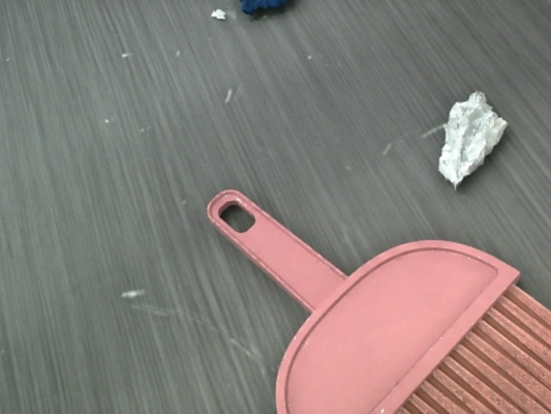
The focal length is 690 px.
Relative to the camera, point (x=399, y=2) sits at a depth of 399 mm.
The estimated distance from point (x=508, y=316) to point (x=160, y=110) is 214 mm.
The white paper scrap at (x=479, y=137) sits 326 mm from the camera.
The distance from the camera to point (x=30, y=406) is 306 mm.
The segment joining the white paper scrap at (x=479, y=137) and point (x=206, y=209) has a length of 137 mm.
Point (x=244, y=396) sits 293 mm from the camera.
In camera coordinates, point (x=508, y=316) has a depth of 286 mm.
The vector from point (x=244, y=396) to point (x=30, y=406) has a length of 98 mm.
